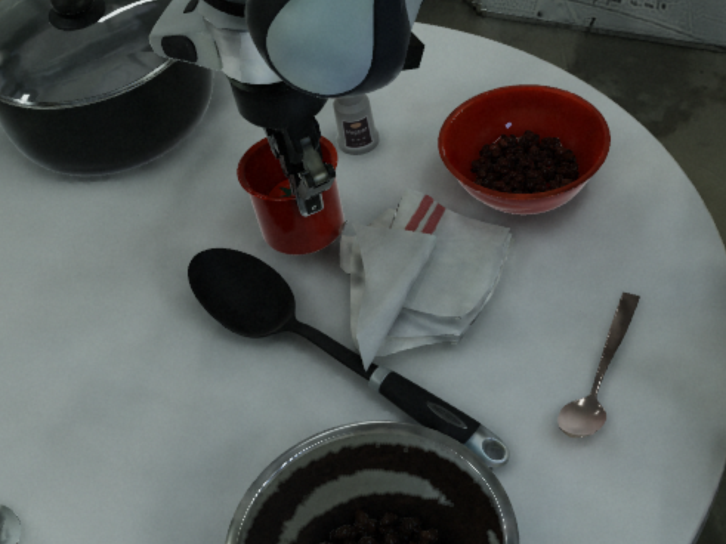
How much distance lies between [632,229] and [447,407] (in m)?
0.270

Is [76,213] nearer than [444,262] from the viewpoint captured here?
No

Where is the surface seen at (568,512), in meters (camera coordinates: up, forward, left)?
(-0.181, 0.774, -0.155)

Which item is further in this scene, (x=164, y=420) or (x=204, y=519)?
(x=164, y=420)

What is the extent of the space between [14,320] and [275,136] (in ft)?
1.117

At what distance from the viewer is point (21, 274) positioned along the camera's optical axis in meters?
1.022

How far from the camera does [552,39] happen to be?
92.70 inches

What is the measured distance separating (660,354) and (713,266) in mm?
112

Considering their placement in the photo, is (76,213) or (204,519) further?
(76,213)

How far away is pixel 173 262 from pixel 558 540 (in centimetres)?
45.9

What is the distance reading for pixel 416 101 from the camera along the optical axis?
1.123 metres

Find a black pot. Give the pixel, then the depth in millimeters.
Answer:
(58, 138), 1050 millimeters

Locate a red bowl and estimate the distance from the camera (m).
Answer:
(587, 136), 1.004 m

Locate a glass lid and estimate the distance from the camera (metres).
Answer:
(53, 45), 1.054 metres

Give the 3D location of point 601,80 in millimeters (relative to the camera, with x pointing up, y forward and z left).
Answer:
(416, 2235, -517)

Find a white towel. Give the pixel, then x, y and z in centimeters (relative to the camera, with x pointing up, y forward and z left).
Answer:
(429, 265), at (0.6, 89.6, -5.8)

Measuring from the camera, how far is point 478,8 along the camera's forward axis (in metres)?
2.435

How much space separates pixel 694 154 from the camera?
2.046m

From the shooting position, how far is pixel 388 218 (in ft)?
3.254

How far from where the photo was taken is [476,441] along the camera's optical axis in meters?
0.805

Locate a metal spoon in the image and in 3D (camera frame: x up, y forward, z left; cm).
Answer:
(583, 423), at (-12.0, 81.3, -17.4)

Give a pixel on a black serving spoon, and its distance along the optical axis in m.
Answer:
(237, 281), 0.953 m

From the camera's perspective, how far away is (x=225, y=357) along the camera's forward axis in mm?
918
